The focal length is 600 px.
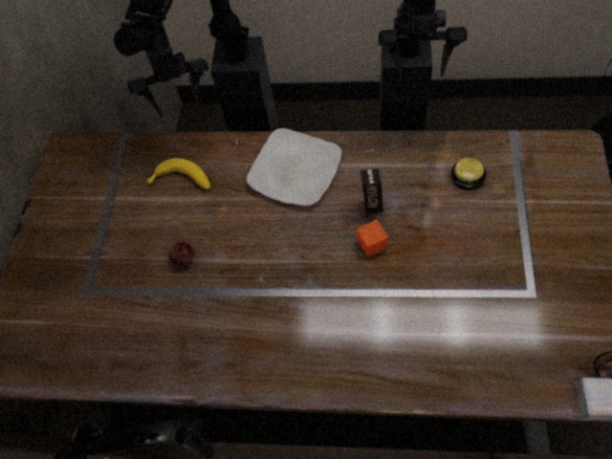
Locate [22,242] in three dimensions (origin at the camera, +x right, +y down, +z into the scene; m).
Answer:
(-0.717, 0.033, 1.526)

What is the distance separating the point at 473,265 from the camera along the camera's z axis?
1.393 meters

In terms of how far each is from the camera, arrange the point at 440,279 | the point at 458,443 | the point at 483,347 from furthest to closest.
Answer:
the point at 458,443 > the point at 440,279 > the point at 483,347

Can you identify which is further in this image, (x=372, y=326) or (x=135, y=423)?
(x=135, y=423)

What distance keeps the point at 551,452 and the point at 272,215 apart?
1.292 m

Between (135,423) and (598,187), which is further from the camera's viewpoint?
(135,423)

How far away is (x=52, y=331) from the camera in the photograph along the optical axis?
1398 mm

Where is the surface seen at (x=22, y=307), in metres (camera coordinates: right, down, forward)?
(-0.674, 0.185, 1.435)

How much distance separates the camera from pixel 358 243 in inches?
56.91

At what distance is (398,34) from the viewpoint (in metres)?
1.319

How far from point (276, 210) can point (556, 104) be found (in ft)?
5.833

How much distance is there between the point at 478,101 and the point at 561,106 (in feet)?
1.193

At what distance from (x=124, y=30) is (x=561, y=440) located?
1.837 metres

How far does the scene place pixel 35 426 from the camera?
1.658m

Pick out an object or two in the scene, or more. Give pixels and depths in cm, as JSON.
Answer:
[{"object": "black box", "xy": [370, 179], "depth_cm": 137.8}, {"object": "orange block", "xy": [365, 233], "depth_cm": 139.4}, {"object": "white plate", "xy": [286, 181], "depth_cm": 154.5}, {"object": "push button", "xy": [469, 169], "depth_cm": 147.2}, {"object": "yellow banana", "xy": [178, 166], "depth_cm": 156.6}]

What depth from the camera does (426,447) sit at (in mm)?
2049

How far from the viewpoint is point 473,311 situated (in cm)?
133.8

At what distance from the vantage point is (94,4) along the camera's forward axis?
77.48 inches
